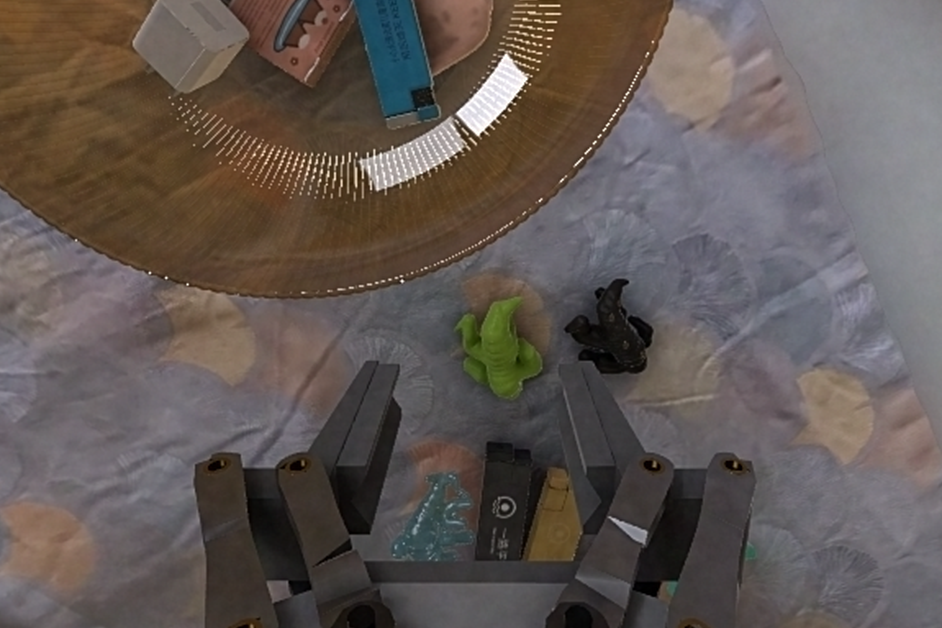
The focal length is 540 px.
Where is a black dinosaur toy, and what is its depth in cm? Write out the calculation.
Location: (618, 356)
Edge pixels: (596, 306), (631, 373)
Span in the image = √((631 - 596)² + (373 - 306)²) = 76 px
Actual span ≈ 3.8 cm
Depth = focal length · actual span / span in the image = 540 · 3.8 / 76 = 27.0 cm
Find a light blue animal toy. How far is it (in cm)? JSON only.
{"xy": [431, 541], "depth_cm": 26.3}
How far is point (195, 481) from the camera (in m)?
0.122
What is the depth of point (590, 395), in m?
0.168
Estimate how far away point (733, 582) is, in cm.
9.6
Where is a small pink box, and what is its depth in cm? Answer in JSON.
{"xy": [315, 15], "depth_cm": 22.5}
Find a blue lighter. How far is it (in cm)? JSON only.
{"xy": [408, 105], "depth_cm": 22.8}
